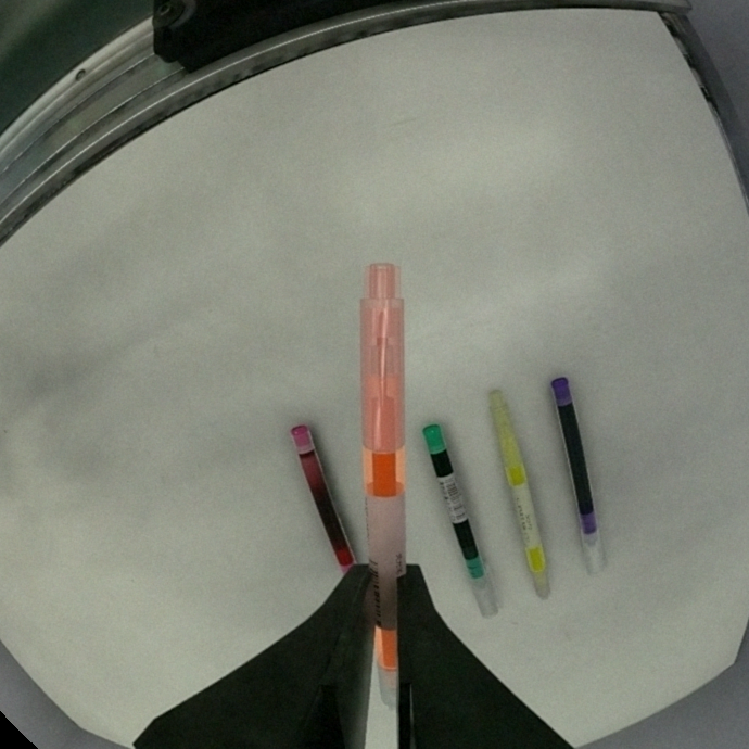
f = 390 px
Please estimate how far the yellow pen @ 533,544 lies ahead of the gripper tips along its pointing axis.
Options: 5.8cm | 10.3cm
10.3cm
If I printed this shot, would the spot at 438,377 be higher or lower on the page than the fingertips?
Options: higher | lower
higher
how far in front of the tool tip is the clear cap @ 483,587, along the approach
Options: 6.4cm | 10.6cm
10.6cm
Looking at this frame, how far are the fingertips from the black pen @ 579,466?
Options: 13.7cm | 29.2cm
13.7cm
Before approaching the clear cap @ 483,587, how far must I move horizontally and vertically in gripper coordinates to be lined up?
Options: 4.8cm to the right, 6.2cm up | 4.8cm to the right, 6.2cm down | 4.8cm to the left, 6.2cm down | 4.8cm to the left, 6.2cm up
4.8cm to the right, 6.2cm down
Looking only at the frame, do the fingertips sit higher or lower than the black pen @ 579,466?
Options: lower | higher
lower
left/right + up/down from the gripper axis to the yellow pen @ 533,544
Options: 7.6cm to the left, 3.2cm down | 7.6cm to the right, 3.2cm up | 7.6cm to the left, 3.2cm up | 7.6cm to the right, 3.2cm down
7.6cm to the right, 3.2cm down
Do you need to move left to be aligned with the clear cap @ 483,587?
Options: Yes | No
No
